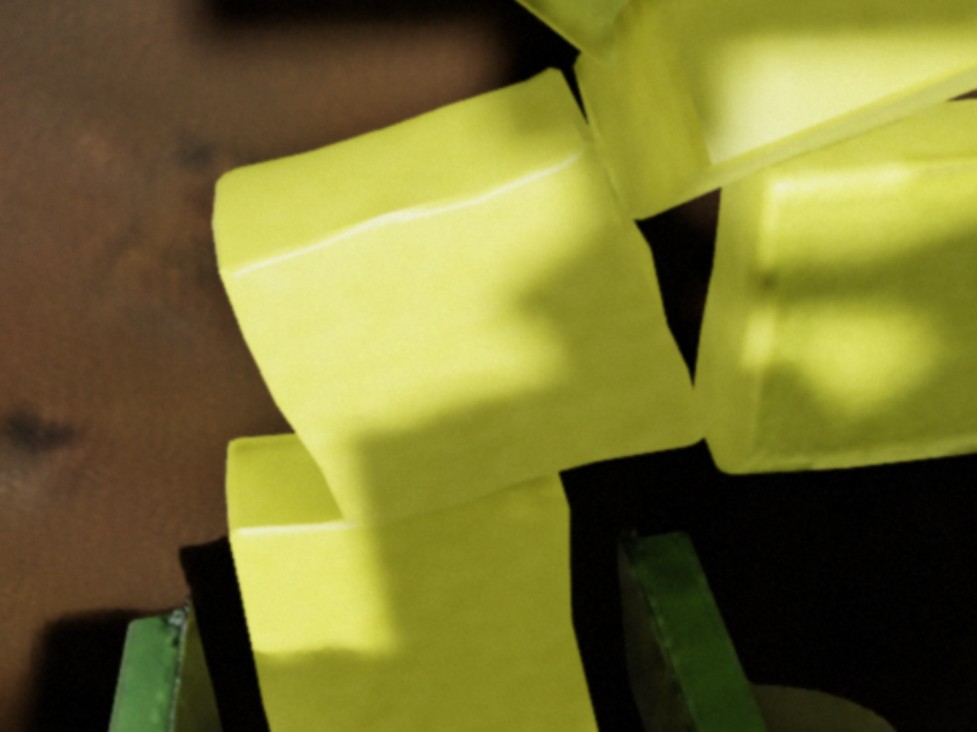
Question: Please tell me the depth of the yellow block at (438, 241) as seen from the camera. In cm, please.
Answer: 13.2 centimetres

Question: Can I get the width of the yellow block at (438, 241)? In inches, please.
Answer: 1.7 inches

